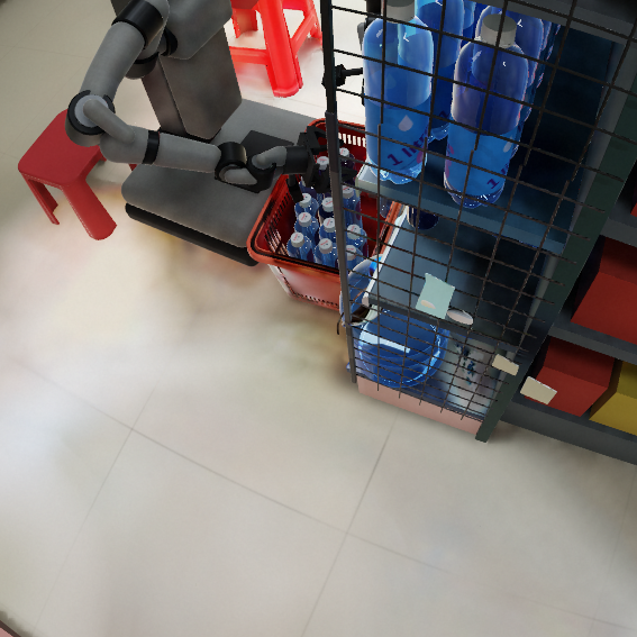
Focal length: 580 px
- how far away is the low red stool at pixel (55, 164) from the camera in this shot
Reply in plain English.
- Seen from the camera, the low red stool at pixel (55, 164) lies at a depth of 1.58 m.
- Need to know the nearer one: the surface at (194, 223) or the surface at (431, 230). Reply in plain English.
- In this photo, of the surface at (194, 223) and the surface at (431, 230), the one closer to the camera is the surface at (431, 230).
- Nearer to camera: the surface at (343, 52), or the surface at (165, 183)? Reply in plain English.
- Comparing the surface at (343, 52) and the surface at (165, 183), the smaller distance from the camera belongs to the surface at (343, 52).
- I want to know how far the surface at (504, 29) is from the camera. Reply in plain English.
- The camera depth at the surface at (504, 29) is 0.44 m.
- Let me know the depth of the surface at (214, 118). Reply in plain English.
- From the look of it, the surface at (214, 118) is 1.40 m from the camera.
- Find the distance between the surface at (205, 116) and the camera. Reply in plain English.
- Relative to the camera, the surface at (205, 116) sits at a depth of 1.37 m.
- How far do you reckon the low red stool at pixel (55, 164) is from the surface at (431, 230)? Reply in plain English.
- Taking depth into account, the low red stool at pixel (55, 164) and the surface at (431, 230) are 1.20 m apart.
